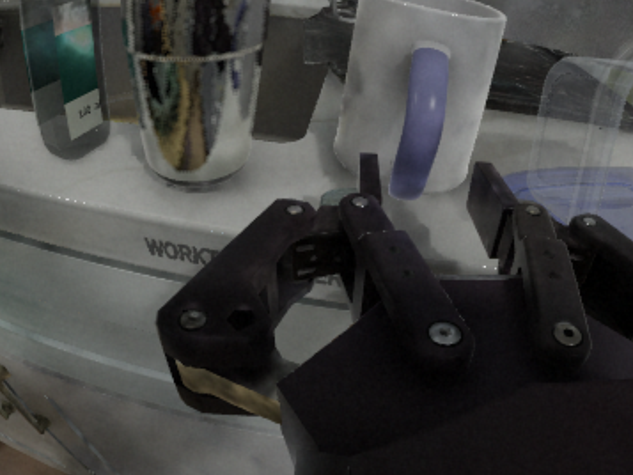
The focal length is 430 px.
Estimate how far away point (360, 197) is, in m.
0.125
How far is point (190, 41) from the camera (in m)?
0.152
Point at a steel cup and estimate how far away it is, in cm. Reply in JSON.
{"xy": [218, 18], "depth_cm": 15.2}
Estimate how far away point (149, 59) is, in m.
0.156
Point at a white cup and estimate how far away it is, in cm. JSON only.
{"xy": [401, 75], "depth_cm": 19.6}
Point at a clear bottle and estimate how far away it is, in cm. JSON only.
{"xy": [57, 77], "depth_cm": 17.5}
